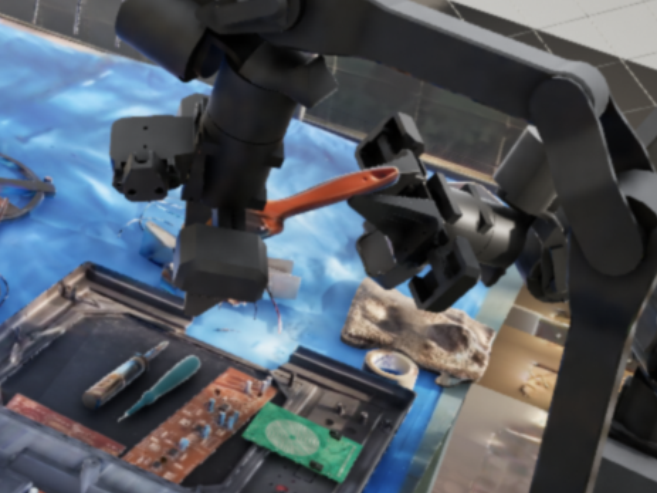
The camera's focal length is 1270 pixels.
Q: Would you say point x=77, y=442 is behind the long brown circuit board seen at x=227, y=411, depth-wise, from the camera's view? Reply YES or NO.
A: NO
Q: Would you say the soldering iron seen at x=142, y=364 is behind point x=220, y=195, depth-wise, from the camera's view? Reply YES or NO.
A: YES
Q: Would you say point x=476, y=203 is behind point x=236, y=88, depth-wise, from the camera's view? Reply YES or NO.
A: YES
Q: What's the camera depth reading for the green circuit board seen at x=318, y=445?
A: About 111.8 cm
